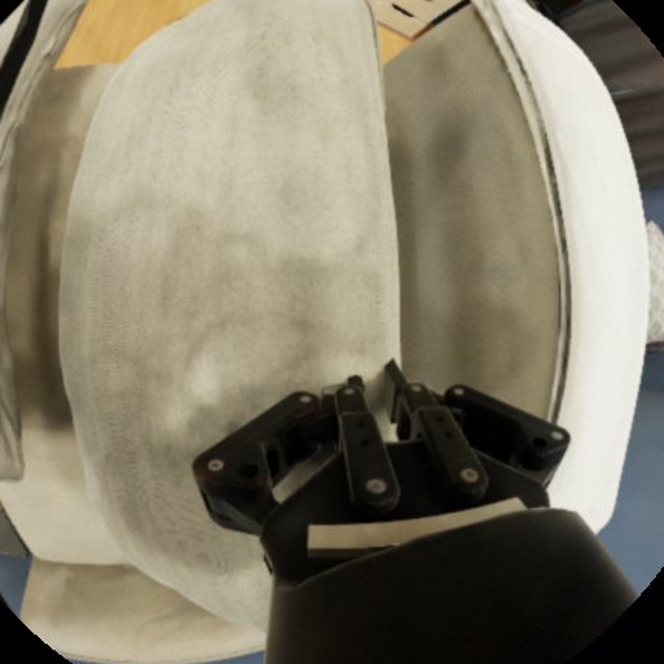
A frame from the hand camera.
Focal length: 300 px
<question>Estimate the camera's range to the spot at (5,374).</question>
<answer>around 15.4 cm</answer>
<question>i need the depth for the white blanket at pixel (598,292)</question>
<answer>around 22.7 cm</answer>
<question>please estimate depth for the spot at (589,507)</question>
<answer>around 26.2 cm</answer>
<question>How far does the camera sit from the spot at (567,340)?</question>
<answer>around 25.6 cm</answer>
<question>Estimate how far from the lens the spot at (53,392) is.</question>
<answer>around 29.4 cm</answer>
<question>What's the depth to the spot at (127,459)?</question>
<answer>around 13.8 cm</answer>
